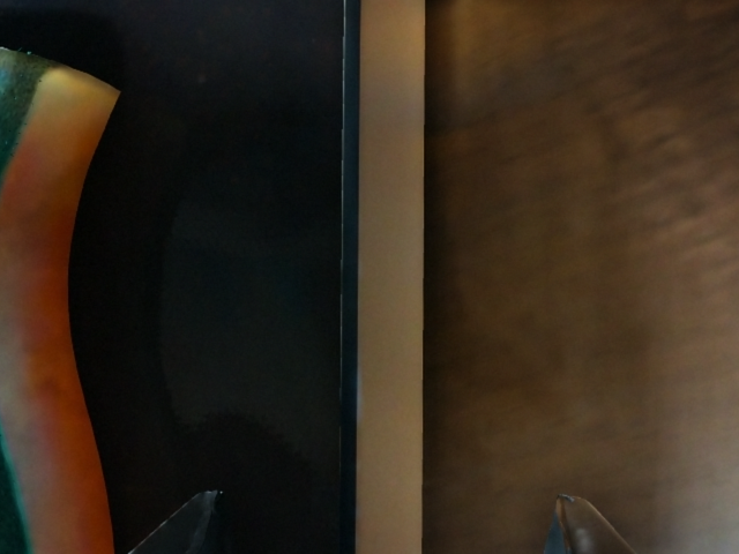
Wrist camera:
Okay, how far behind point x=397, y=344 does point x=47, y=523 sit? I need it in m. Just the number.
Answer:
0.023
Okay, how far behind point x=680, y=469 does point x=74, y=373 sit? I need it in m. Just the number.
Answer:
0.027
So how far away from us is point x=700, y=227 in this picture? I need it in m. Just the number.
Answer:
0.112
